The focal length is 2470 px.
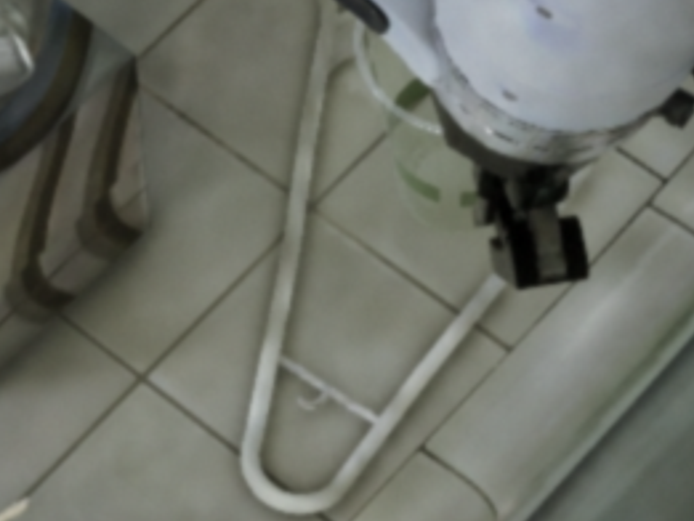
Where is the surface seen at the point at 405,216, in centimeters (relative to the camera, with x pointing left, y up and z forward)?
(-2.6, 1.9, 109.3)

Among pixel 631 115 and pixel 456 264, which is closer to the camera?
pixel 631 115

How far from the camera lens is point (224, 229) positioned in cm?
108.9

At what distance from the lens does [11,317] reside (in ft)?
3.379

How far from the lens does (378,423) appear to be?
1032 millimetres

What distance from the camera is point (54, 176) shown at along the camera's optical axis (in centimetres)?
98.3

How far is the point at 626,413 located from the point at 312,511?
0.176m

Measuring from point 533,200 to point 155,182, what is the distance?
0.873 ft

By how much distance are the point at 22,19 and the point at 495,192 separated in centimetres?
20.7

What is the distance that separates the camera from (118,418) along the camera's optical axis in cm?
104.1

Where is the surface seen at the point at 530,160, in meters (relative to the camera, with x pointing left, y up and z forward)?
(-0.060, 0.033, 0.810)

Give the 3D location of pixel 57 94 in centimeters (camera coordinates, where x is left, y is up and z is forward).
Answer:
(11.4, 6.5, 96.7)

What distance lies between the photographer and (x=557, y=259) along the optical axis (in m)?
0.887

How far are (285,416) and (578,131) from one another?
311 mm

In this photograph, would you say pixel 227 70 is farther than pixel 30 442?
Yes

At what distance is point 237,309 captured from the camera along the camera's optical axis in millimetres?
1068

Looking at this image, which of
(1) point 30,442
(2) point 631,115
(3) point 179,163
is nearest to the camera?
(2) point 631,115

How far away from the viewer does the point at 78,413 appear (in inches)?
41.04

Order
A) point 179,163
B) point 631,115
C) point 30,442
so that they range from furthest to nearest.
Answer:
point 179,163 → point 30,442 → point 631,115

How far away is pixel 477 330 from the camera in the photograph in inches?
41.89

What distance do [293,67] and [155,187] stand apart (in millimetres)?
89

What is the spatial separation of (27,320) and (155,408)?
66 millimetres
